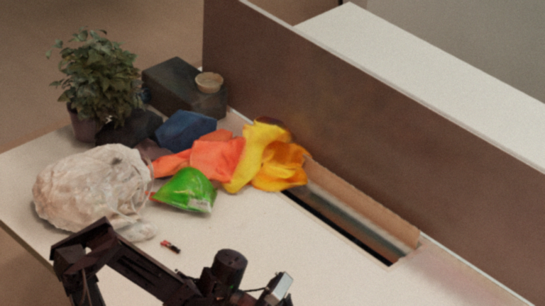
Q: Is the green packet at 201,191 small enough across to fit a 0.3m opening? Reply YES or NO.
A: YES
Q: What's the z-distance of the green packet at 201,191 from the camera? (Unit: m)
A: 2.49m
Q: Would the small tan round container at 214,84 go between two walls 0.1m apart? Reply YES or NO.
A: YES
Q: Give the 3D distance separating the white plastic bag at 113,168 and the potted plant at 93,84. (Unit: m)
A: 0.23m
